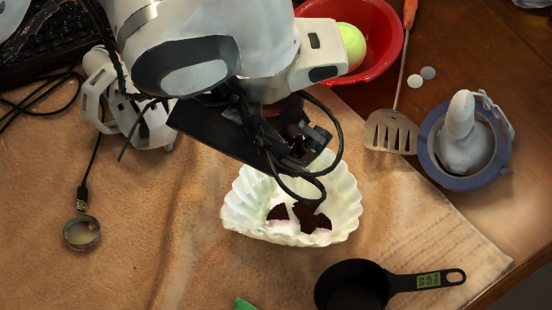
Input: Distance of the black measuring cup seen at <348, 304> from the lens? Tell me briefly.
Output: 208 centimeters from the camera.
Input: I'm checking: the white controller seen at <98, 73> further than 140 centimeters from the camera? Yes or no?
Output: yes
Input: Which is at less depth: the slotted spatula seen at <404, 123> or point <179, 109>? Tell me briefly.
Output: Looks like point <179, 109>.
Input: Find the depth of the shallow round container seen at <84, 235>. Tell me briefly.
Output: 218 centimeters or so.
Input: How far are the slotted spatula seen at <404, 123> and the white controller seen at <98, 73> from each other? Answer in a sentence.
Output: That's roughly 37 centimeters.
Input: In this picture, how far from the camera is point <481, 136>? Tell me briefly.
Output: Somewhere near 214 centimeters.
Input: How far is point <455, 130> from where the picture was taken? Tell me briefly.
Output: Roughly 210 centimeters.
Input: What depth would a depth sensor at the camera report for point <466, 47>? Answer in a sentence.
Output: That's 227 centimeters.
